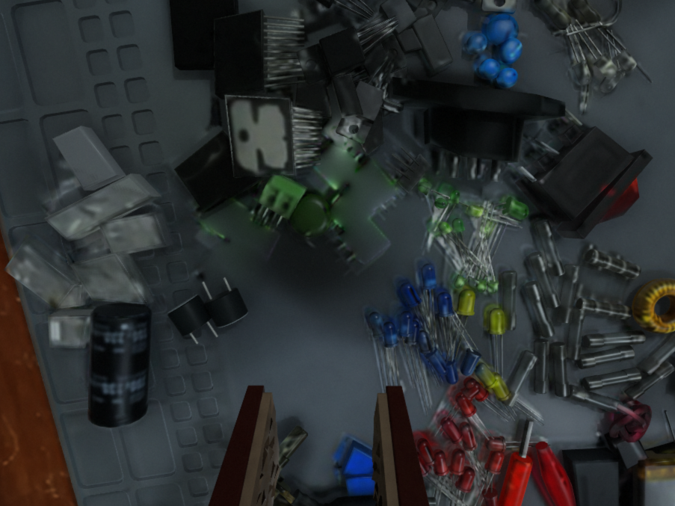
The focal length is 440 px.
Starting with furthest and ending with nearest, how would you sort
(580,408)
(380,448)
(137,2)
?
(580,408), (137,2), (380,448)

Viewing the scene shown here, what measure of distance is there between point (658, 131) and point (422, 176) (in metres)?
0.08

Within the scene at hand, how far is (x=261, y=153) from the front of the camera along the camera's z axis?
0.466 ft

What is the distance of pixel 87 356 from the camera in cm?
16.1

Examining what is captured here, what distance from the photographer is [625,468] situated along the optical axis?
0.525 ft

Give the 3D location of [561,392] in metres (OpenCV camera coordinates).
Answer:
(0.081, 0.051, 0.158)

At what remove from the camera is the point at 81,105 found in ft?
0.48

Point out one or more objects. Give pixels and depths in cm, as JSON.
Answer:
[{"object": "black power socket", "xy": [497, 122], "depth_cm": 13.2}, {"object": "black transistor", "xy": [346, 47], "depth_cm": 13.6}, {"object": "glass fuse", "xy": [550, 244], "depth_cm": 15.0}, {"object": "green terminal", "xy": [275, 193], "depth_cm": 14.4}, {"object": "grey block", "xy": [79, 148], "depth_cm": 14.1}, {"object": "rocker switch", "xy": [588, 188], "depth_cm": 14.0}]

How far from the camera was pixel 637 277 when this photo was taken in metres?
0.16

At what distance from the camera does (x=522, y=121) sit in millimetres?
138

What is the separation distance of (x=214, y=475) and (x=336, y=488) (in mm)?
47

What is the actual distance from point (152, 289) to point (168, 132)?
55mm

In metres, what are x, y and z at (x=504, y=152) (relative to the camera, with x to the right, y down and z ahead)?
(0.051, -0.031, 0.133)

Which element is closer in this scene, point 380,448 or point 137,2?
point 380,448

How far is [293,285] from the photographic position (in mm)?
156

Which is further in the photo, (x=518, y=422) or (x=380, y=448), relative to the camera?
(x=518, y=422)

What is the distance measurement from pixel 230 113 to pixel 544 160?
0.10 metres

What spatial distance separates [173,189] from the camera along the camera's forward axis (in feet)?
0.50
